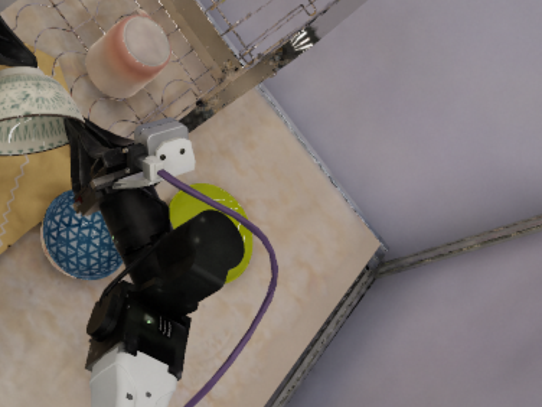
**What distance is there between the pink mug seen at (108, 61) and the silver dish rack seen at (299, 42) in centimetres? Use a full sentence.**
From the pink mug seen at (108, 61) to the silver dish rack seen at (299, 42) it is 32.1 cm.

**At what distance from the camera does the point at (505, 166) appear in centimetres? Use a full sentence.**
In camera coordinates, the point at (505, 166) has a depth of 130.8 cm.

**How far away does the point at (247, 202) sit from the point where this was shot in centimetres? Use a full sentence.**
The z-distance from the camera to the point at (247, 202) is 134.7 cm.

